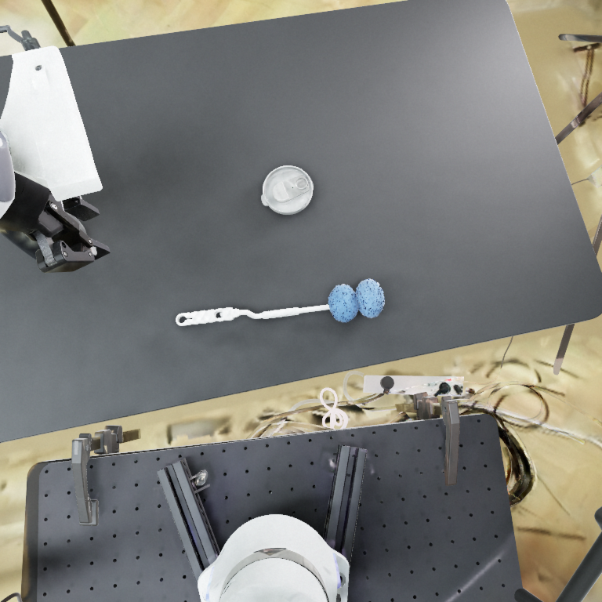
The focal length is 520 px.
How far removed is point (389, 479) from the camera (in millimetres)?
711

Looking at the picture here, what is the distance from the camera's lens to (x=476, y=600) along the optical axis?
0.683 metres

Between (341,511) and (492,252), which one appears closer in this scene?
(341,511)

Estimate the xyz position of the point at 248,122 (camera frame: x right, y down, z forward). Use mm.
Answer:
(-96, -325, 940)

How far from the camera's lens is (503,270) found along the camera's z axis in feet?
2.961

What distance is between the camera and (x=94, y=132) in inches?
36.22

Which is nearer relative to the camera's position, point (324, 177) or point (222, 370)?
point (222, 370)

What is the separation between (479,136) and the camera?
37.78 inches

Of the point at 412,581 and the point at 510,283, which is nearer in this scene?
the point at 412,581

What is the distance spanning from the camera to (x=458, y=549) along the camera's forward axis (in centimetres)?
69.5

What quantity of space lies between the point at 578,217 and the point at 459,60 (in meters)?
0.374

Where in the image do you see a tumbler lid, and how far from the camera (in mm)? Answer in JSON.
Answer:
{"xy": [285, 191], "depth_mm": 896}

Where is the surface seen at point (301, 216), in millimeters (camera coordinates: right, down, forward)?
(1, -148, 905)

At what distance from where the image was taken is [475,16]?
40.15 inches

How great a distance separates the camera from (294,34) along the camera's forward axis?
0.988 m

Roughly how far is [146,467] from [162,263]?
336 mm

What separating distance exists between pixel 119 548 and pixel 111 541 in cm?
1.4

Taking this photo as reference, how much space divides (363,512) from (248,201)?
21.09 inches
